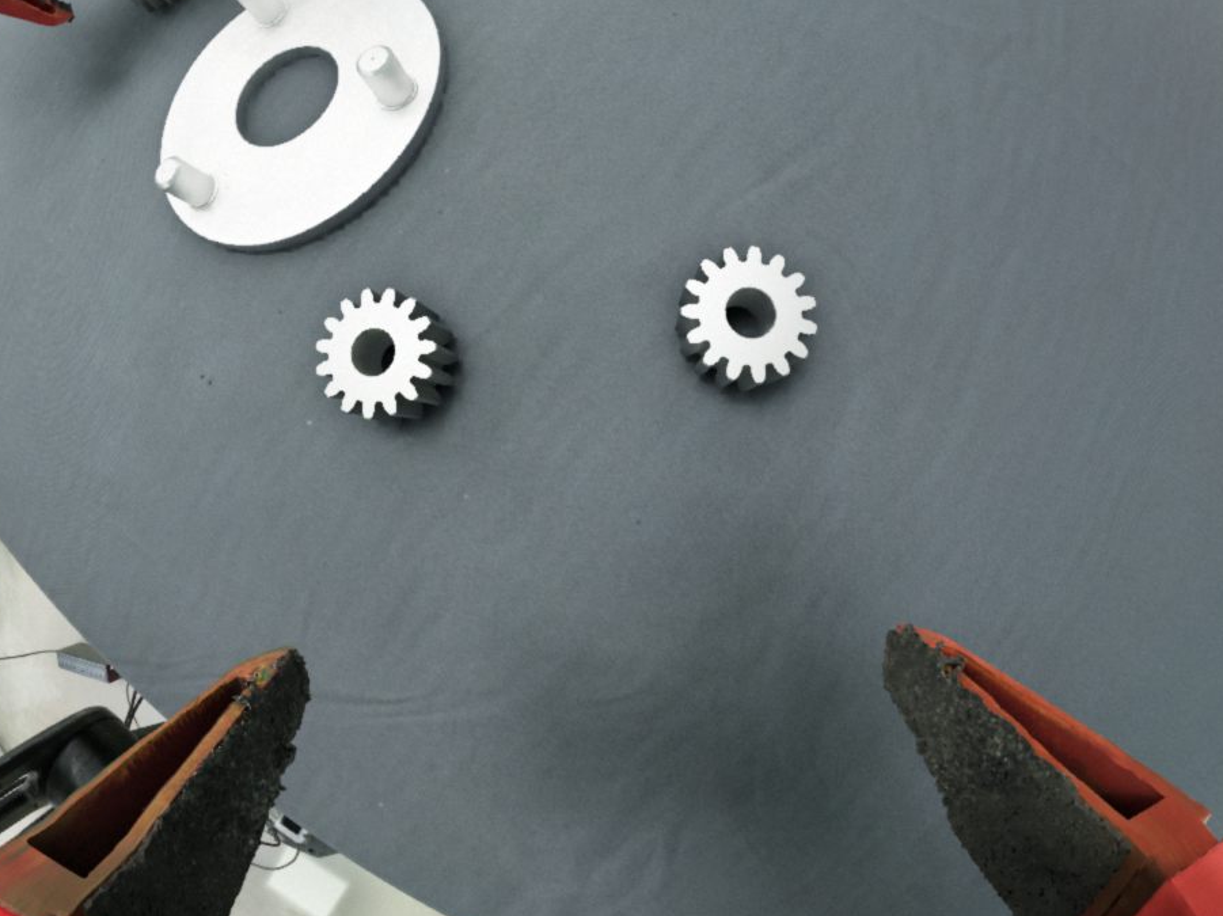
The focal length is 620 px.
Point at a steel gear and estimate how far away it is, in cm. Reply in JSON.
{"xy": [417, 337], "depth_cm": 18.5}
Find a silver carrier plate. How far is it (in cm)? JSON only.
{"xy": [213, 187], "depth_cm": 21.3}
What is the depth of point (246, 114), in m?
0.222
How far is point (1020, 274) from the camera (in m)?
0.180
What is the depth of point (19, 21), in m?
0.255
